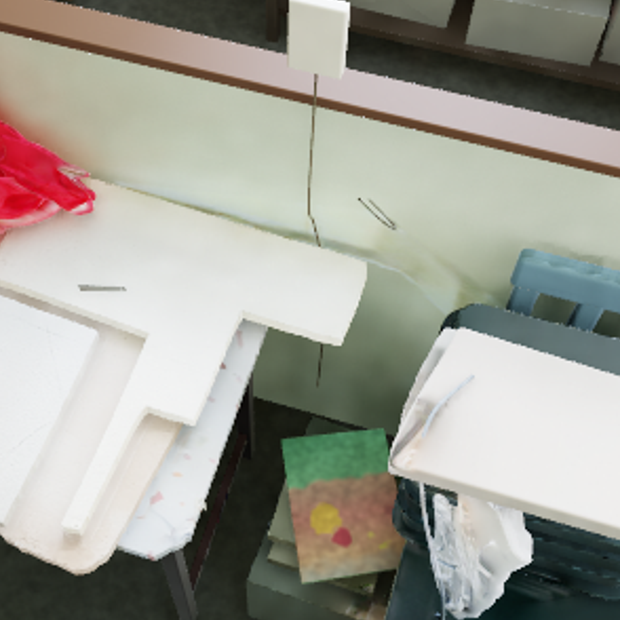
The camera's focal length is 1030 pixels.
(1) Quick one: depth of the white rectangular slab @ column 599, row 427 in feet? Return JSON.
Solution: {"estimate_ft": 4.8}
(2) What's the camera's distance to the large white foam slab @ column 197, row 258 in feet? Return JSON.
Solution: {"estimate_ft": 5.6}
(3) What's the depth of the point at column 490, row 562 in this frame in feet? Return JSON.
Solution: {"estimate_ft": 4.7}
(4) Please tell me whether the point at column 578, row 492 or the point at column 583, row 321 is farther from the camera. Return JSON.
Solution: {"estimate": "point at column 583, row 321"}
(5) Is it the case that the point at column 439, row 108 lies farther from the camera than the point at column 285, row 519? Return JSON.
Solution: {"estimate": false}
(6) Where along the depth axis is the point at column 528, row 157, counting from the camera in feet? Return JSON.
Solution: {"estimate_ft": 4.8}
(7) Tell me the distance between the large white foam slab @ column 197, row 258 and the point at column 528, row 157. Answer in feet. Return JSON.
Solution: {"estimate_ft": 1.8}
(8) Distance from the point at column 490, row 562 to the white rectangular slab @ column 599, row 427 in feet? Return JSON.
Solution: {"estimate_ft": 0.8}
